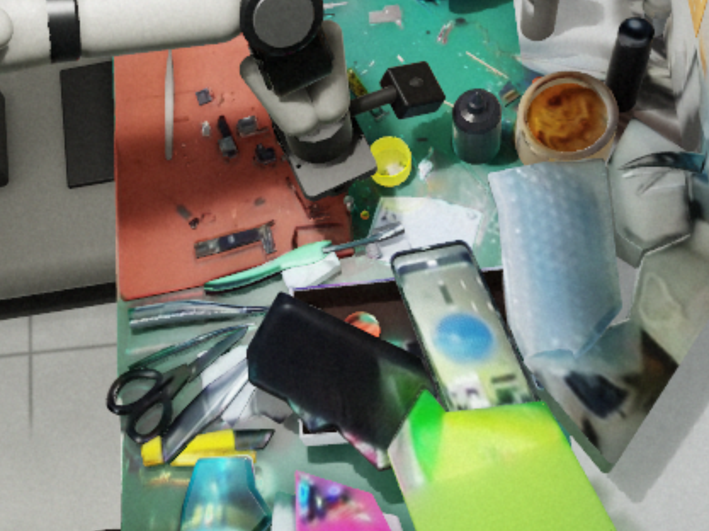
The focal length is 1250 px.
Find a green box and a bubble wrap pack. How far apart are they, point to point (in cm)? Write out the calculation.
Green box: pixel (492, 465), depth ≈ 101.8 cm
Bubble wrap pack: pixel (551, 242), depth ≈ 107.1 cm
Offset across the image ≈ 19.4 cm
Depth offset = 107.1 − 101.8 = 5.3 cm
Distance = √(offset across the image² + depth offset²) = √(19.4² + 5.3²) = 20.1 cm
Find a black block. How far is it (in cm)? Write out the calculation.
Pixel: (332, 358)
Edge pixels: (255, 333), (404, 417)
Size in pixels = √((404 − 255)² + (417 − 333)²) = 171 px
Real size ≈ 14.9 cm
Depth = focal length × real size ÷ size in pixels = 1250 × 14.9 ÷ 171 = 108.9 cm
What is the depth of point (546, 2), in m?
1.112
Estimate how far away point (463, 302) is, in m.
1.075
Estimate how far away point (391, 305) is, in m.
1.129
